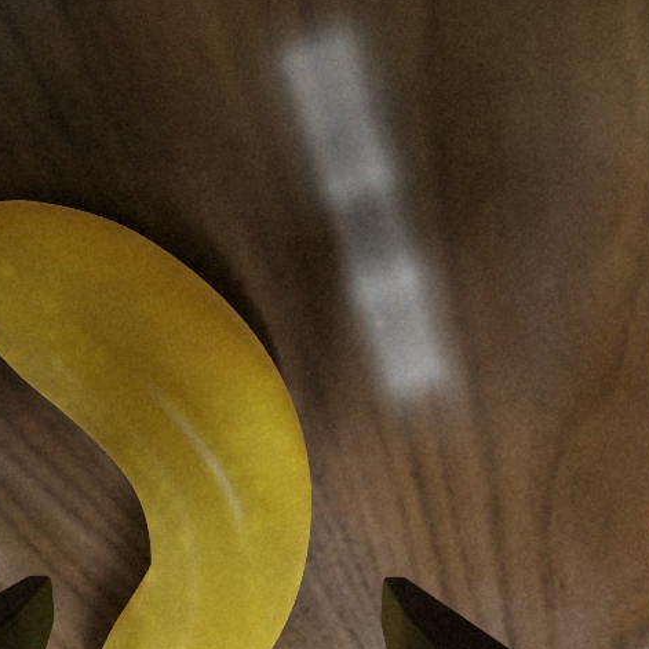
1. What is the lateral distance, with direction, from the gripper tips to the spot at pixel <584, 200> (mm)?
Best guess: 70 mm to the right.
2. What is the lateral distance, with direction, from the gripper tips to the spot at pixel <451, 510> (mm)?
Best guess: 58 mm to the right.
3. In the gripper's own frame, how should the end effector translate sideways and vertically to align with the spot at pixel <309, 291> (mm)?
Go 18 mm to the right and 53 mm up.
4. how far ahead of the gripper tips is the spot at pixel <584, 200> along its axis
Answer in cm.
Still 1.7 cm.
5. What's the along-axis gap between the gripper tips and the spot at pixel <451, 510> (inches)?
Roughly 1.6 in.
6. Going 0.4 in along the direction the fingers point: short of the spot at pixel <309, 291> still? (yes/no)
Yes
